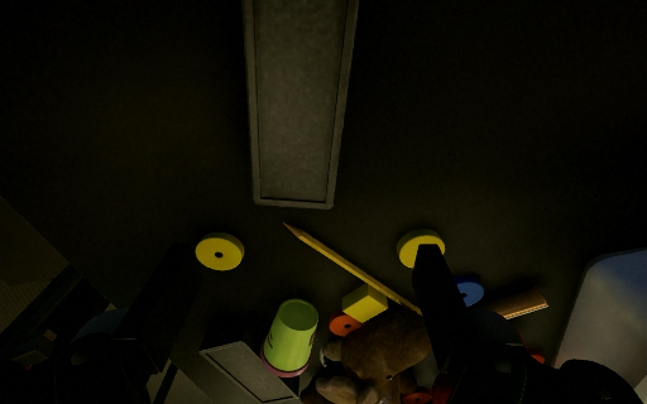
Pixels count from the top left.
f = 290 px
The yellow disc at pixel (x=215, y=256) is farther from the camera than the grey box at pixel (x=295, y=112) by 80 millimeters.
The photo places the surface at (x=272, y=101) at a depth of 145 millimeters.
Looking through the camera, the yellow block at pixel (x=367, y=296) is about 247 millimeters away.
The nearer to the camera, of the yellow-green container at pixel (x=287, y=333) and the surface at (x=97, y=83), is the surface at (x=97, y=83).
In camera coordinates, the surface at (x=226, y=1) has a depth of 144 millimeters.
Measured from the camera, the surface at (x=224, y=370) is 291 millimeters away.
